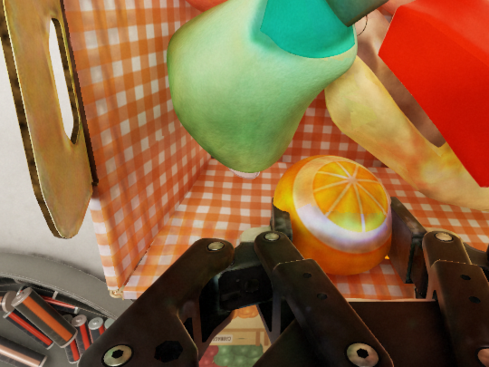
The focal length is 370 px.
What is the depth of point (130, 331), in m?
0.082
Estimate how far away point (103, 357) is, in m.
0.075
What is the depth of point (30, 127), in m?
0.079
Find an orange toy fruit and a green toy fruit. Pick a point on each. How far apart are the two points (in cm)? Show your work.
Orange toy fruit: at (321, 188), depth ≈ 14.7 cm
Green toy fruit: at (283, 24), depth ≈ 11.9 cm
Difference across the image ≈ 5.6 cm
Depth difference = 14.7 - 11.9 = 2.8 cm
Straight-line distance = √(difference across the image² + depth difference²) = √(5.6² + 2.8²) = 6.3 cm
